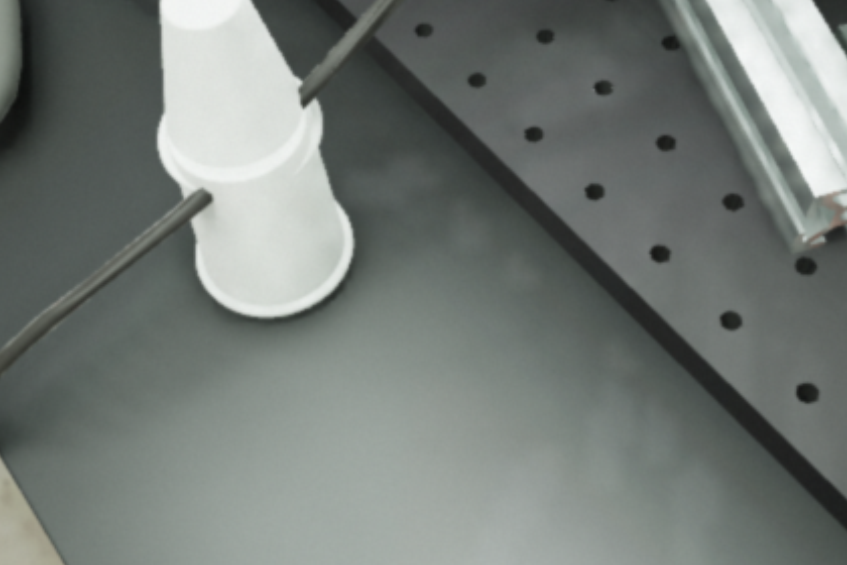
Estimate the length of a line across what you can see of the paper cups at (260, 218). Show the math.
True size ~ 3.7 cm
Edge pixels: (196, 233), (334, 201)
Size in the image = sqrt((334 - 196)**2 + (233 - 201)**2) = 142 px
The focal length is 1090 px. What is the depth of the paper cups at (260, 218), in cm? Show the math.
Depth = focal length * true size / size in the image = 1090 * 3.7 / 142 = 28.4 cm
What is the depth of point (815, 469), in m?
0.254
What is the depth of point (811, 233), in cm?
27.4
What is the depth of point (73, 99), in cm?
34.5
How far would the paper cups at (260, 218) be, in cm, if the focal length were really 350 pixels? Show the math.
Depth = focal length * true size / size in the image = 350 * 3.7 / 142 = 9.1 cm
